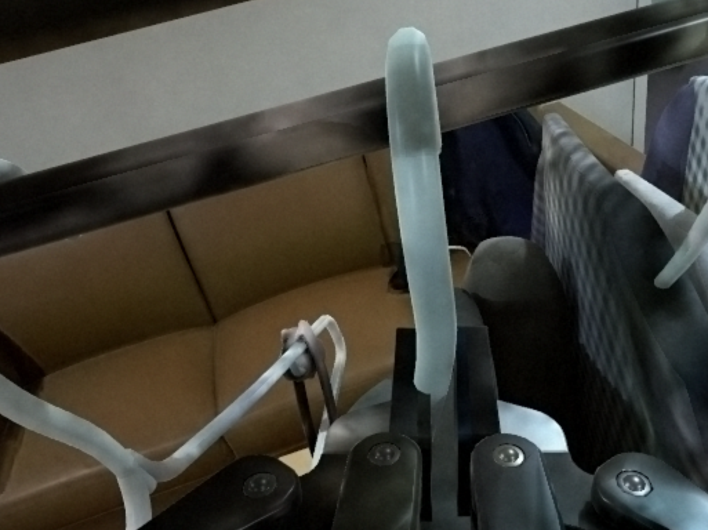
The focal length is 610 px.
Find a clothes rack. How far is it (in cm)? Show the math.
Location: (279, 151)
Opposite edges: (178, 132), (197, 201)
Apparent size = sqrt((197 - 178)^2 + (201 - 132)^2) = 72 px
True size ≈ 1.6 cm
Depth = focal length * true size / apparent size = 610 * 1.6 / 72 = 13.6 cm
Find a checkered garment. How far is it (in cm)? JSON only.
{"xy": [631, 388], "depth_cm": 27.9}
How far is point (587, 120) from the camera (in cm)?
185.3
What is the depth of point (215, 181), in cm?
14.7
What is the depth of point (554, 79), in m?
0.154
